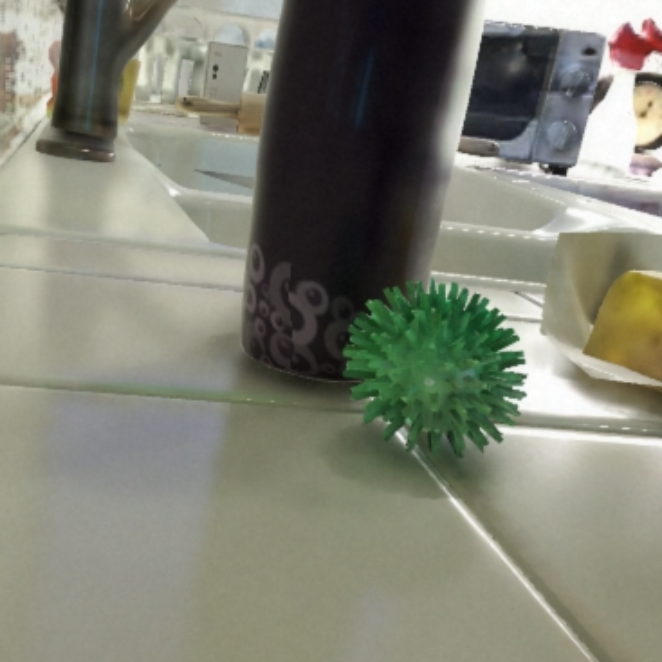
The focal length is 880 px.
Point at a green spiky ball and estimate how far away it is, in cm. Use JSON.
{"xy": [455, 383], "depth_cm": 17.4}
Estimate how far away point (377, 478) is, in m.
0.174
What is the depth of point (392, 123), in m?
0.199
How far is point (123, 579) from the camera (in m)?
0.127
